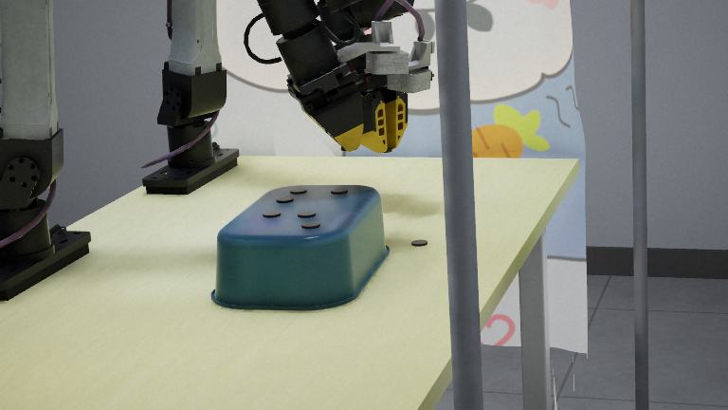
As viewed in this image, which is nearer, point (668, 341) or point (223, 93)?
point (223, 93)

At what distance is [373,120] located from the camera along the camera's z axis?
165.9 centimetres

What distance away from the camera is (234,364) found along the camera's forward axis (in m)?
1.222

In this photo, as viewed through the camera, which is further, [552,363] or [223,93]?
[552,363]

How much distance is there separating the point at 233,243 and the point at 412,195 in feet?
1.565

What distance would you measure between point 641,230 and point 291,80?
0.700 metres

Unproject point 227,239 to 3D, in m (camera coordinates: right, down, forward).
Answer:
(-0.138, 0.035, 1.369)

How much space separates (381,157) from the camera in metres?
2.034

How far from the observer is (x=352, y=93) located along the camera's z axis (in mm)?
1485

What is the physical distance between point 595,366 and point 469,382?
2312 millimetres

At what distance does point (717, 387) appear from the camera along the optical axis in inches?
117.65

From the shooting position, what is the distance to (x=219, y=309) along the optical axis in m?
1.377

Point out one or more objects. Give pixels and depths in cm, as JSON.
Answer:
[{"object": "blue storage box", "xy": [284, 266], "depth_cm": 135.2}]

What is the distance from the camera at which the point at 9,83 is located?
1469 millimetres

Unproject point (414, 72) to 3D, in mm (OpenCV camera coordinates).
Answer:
(61, -159, 1626)

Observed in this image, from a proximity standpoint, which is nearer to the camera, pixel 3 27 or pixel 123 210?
pixel 3 27

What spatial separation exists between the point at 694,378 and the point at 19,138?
1.985 metres

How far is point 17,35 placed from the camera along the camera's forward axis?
1.456 metres
